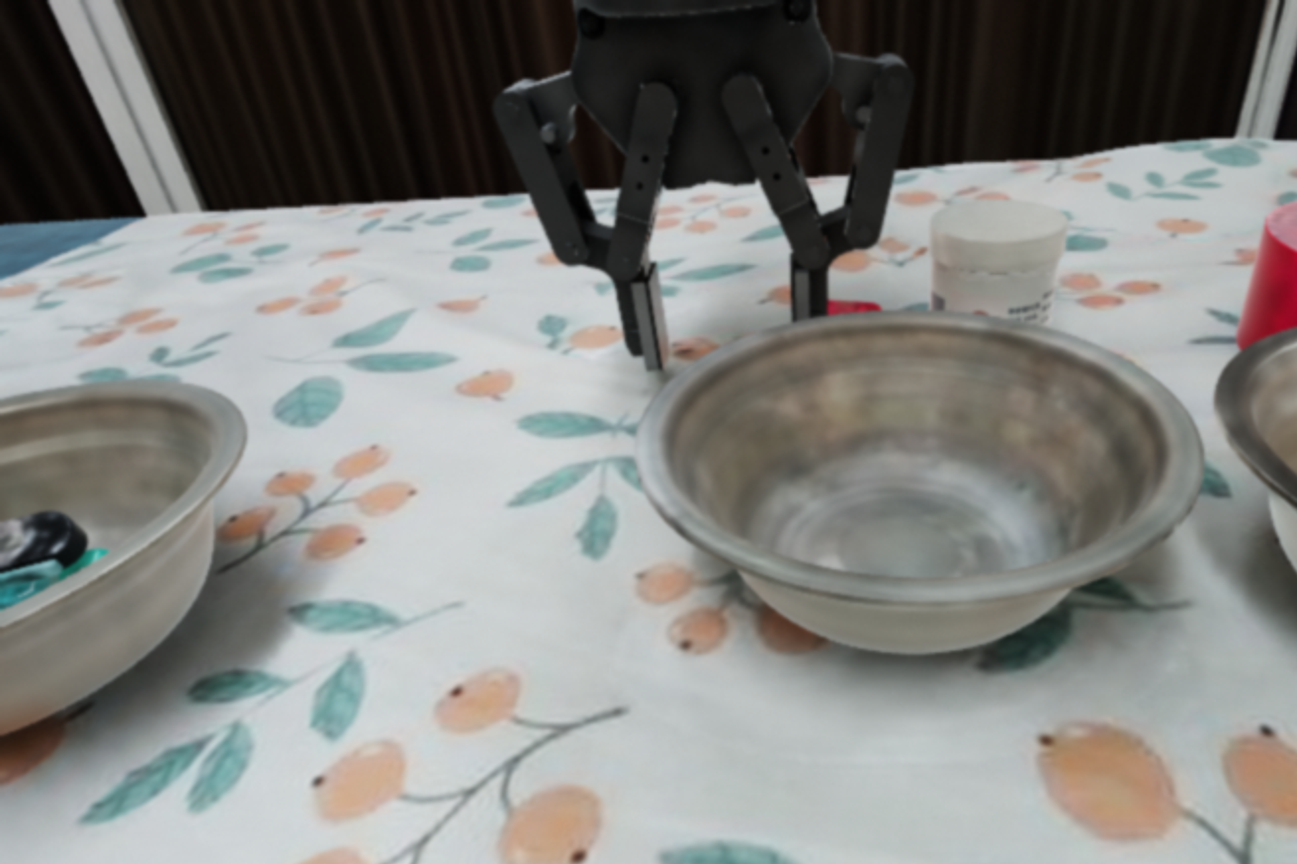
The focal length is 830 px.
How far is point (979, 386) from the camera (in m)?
0.252
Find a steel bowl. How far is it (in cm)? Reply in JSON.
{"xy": [995, 520], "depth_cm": 24.2}
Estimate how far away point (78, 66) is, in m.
0.674
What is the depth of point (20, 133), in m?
0.689
